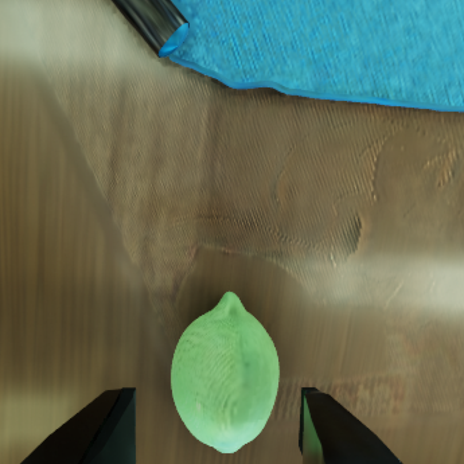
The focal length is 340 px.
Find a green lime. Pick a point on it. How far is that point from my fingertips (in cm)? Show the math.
Where the fingertips would meet: pixel (219, 420), depth ≈ 11.3 cm
Green lime: pixel (214, 392), depth ≈ 11.8 cm
Forward = object depth − fingertip depth = 11.8 − 11.3 = 0.5 cm
Right of the fingertips ≈ -0.2 cm
Down from the fingertips ≈ -0.8 cm
Distance = √(forward² + right² + down²) = √(0.5² + (-0.2)² + (-0.8)²) = 1.0 cm
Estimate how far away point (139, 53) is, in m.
0.139
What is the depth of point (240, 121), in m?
0.144
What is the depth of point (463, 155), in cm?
14.9
